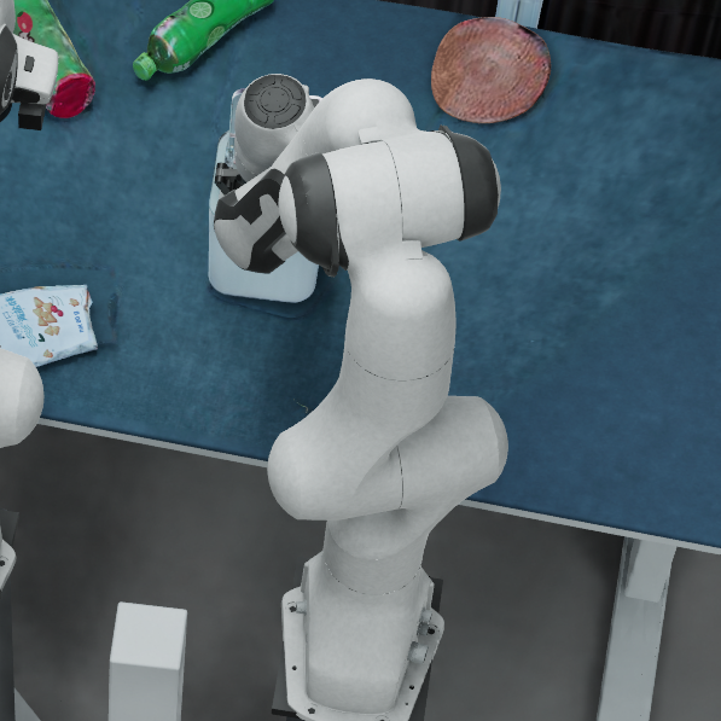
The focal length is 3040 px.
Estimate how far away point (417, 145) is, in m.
2.986
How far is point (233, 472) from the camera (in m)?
4.457
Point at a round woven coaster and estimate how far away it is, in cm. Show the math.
Position in the image: (510, 77)
Edges: (432, 70), (550, 70)
Size in the image = 550 - 432 = 118 px
Actual size ~ 15.3 cm
Distance from the camera = focal length * actual size / size in the image = 3040 * 15.3 / 118 = 394.2 cm
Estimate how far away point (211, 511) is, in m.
4.421
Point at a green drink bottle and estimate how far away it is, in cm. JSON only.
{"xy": [199, 33], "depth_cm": 390.1}
